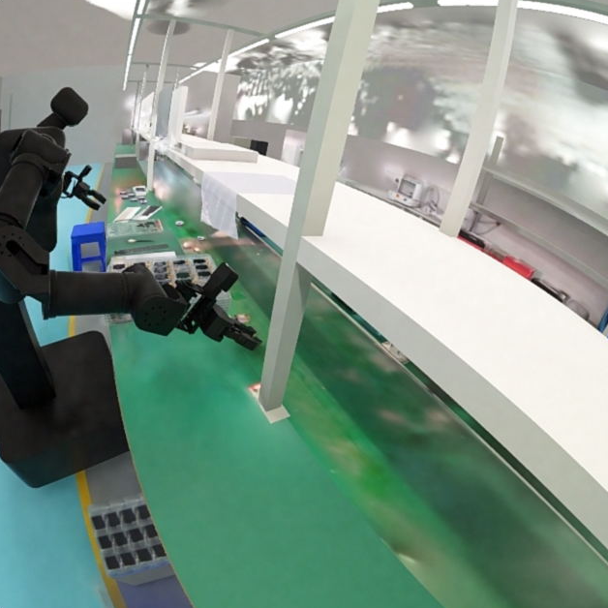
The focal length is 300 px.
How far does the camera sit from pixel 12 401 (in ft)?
2.428

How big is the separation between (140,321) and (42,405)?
2.880ft

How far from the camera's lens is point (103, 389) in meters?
0.961

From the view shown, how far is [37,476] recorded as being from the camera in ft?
2.181

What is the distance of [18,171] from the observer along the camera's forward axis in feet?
1.103

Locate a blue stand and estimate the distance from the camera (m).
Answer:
(93,234), 1.786 m

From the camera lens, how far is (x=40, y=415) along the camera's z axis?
756 millimetres

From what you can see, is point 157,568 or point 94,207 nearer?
point 157,568

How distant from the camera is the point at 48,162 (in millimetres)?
415

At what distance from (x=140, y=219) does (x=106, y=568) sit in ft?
5.144

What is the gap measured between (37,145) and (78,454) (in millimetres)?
1014

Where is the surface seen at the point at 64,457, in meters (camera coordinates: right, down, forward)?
(-0.873, 0.558, 0.743)

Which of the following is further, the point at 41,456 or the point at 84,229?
the point at 84,229

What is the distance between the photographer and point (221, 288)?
614 millimetres

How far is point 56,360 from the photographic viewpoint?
3.239 ft

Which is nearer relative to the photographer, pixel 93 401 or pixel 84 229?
pixel 93 401

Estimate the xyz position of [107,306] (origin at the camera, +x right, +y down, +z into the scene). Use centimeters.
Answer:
(-33.0, 0.4, 43.1)

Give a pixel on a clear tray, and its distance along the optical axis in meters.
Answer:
(176, 267), 0.942 meters

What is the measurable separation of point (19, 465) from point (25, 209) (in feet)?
3.000
